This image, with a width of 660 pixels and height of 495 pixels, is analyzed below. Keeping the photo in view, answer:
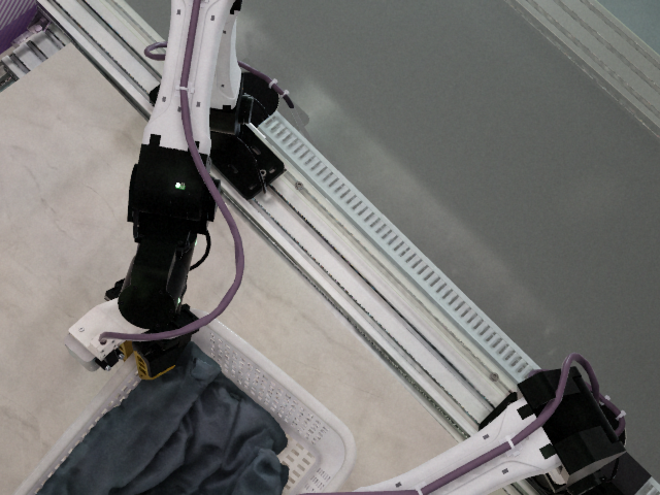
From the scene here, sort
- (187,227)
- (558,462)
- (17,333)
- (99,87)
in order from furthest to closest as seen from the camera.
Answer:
(99,87) > (17,333) > (187,227) > (558,462)

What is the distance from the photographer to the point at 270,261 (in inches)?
62.88

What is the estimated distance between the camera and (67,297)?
1.555 meters

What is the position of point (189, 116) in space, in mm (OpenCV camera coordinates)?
(-136, -127, 1207)

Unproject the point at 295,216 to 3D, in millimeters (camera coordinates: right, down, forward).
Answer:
(-45, -41, 1635)

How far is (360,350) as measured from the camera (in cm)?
156.3

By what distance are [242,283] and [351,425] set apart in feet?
0.743

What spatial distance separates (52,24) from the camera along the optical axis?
172.3cm

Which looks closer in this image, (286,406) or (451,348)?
(286,406)

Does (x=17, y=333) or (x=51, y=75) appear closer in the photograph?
(x=17, y=333)

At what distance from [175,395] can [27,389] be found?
227 mm

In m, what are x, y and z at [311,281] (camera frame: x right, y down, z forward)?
(-0.023, 0.043, 1.614)

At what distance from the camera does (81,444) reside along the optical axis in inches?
53.27

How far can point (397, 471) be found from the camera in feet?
4.949

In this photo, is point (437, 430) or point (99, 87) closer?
point (437, 430)

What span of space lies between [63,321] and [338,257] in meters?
0.357

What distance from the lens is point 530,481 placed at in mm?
1505

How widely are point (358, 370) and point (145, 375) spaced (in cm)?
30.6

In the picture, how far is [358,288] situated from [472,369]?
17.7 centimetres

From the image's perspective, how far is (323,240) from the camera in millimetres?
1625

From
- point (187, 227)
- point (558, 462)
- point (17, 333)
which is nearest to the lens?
point (558, 462)

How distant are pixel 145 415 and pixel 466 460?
17.30 inches

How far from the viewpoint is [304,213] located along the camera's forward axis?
1.628m
